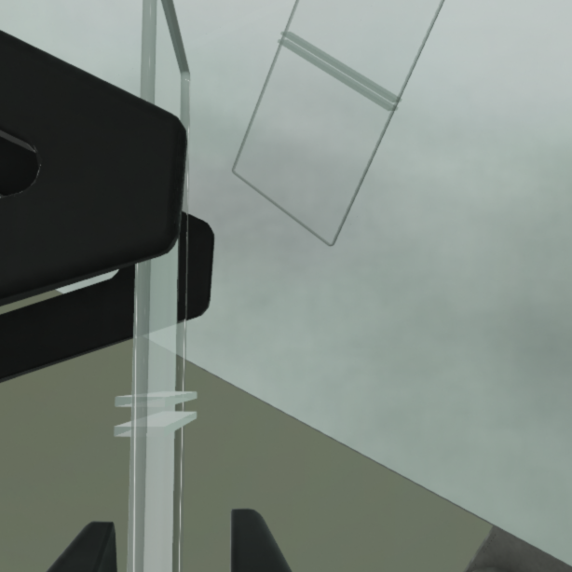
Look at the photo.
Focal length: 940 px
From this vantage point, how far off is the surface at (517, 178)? 277 millimeters
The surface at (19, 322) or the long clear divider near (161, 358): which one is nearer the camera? The long clear divider near (161, 358)
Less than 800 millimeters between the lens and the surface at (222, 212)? Yes
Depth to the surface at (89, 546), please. 102 millimeters
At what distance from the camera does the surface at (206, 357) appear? 383 millimeters
